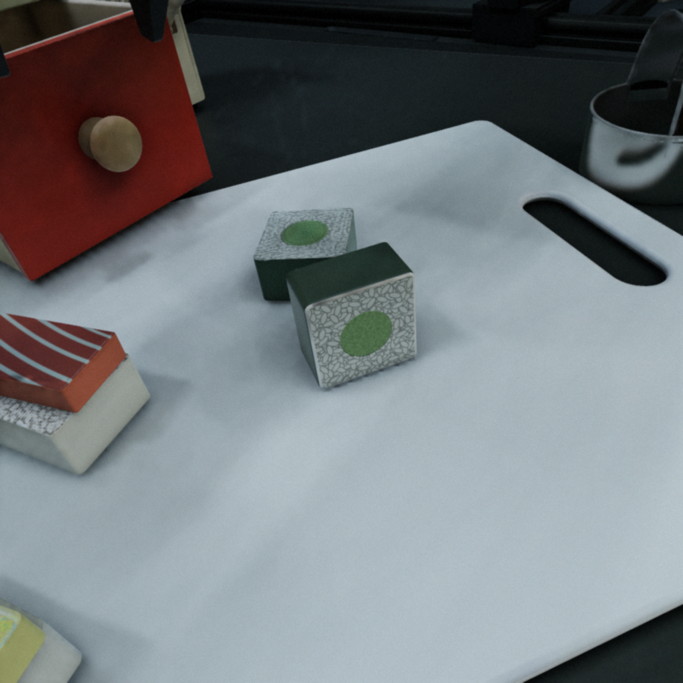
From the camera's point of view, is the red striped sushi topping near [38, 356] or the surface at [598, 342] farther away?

surface at [598, 342]

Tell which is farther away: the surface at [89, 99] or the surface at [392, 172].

surface at [392, 172]

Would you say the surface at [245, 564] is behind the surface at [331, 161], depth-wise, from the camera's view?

No.

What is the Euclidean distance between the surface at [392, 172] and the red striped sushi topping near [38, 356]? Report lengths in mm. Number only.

209

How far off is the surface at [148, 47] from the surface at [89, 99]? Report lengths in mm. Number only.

40

